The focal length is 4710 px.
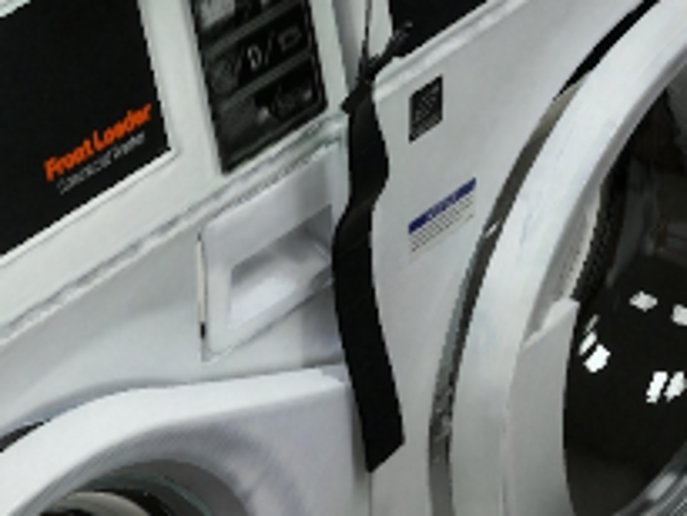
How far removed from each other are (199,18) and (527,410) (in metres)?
0.46

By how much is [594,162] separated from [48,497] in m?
0.55

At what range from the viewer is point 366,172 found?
9.498ft

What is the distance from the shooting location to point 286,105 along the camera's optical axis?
2884mm

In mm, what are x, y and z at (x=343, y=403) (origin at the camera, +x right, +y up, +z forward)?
(0, -92, 2987)

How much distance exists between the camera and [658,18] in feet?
10.50

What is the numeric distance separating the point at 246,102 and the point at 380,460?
295 mm

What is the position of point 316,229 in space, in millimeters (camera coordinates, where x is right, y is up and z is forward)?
(-17, 18, 2971)

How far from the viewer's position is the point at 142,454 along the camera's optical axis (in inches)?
110.47

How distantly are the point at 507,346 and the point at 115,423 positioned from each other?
1.345 feet

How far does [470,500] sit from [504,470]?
0.04 metres

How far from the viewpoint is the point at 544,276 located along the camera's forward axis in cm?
311.2

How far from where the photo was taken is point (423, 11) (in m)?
2.98

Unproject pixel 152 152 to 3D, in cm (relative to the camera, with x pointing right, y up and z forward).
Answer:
(-11.3, 6.2, 279.2)

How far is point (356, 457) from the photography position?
3.02 metres

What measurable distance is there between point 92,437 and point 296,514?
242 mm

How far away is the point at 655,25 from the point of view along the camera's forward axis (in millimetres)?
3195

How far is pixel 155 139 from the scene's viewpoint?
2793 mm
